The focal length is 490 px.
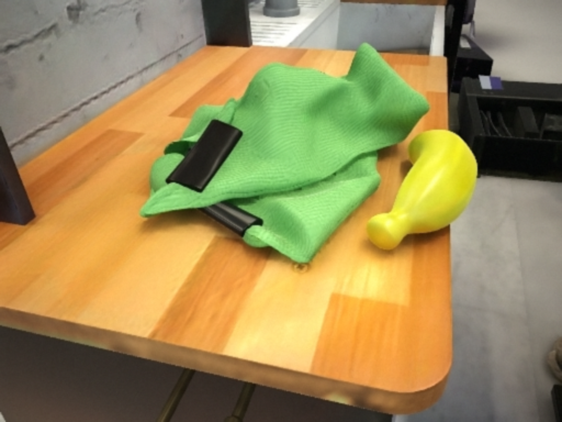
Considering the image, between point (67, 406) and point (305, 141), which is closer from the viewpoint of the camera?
point (305, 141)

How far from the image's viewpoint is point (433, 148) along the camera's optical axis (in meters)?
0.232

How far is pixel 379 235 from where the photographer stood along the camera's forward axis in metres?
0.210

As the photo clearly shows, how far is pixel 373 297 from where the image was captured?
0.193 metres

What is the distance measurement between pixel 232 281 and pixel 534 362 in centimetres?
84.7

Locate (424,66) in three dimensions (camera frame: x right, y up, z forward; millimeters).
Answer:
(131, 132, 445)

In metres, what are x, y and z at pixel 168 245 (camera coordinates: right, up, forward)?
(-0.052, -0.016, 0.224)

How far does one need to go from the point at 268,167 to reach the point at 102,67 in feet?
0.613

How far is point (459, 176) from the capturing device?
219 millimetres

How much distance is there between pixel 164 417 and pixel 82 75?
0.234 metres

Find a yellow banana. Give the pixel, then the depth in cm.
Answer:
(444,177), 21.4 cm

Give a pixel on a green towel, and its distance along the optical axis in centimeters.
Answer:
(333, 131), 27.8 centimeters

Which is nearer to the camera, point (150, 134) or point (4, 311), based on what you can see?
point (4, 311)

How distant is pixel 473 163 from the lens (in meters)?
0.234

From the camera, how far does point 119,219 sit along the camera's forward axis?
0.242m

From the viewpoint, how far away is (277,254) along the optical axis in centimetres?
21.7

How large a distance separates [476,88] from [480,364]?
1148 millimetres

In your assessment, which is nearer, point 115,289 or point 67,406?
point 115,289

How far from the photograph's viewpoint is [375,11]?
30.17 inches
